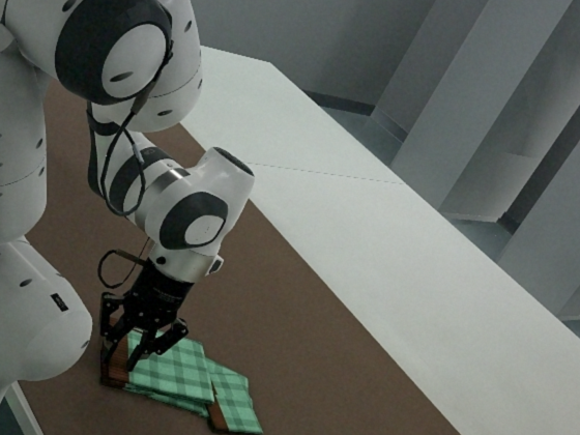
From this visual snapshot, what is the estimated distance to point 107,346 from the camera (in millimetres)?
1209

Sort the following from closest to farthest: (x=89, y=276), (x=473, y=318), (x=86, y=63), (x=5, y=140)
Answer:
(x=86, y=63)
(x=5, y=140)
(x=89, y=276)
(x=473, y=318)

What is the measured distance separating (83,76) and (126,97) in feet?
0.173

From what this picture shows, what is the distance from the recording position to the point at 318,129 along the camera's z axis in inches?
107.77

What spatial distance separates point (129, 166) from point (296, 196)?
1.134 meters

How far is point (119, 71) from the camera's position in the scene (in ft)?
2.233

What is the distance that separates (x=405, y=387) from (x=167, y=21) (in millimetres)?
1070

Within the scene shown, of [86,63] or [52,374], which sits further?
[52,374]

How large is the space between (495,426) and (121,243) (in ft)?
2.611

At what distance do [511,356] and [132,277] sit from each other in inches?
36.88

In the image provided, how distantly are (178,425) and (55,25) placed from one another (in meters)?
0.706

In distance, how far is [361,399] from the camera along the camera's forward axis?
59.23 inches

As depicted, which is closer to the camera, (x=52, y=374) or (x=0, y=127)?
(x=0, y=127)

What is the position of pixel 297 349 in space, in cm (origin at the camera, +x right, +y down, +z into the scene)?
(1.4, 24.0, 154.4)

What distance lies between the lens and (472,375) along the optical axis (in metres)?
1.790

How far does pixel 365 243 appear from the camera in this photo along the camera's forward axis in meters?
2.120

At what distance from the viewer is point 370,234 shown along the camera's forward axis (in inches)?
86.14

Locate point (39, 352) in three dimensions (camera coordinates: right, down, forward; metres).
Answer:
(-0.246, 0.133, 0.825)

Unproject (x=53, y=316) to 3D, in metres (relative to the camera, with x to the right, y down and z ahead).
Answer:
(-0.233, 0.097, 0.829)

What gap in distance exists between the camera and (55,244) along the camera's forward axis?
1458 millimetres

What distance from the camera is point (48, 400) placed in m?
1.130

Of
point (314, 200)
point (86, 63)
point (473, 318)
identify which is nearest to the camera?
point (86, 63)

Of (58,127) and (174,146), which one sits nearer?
(58,127)
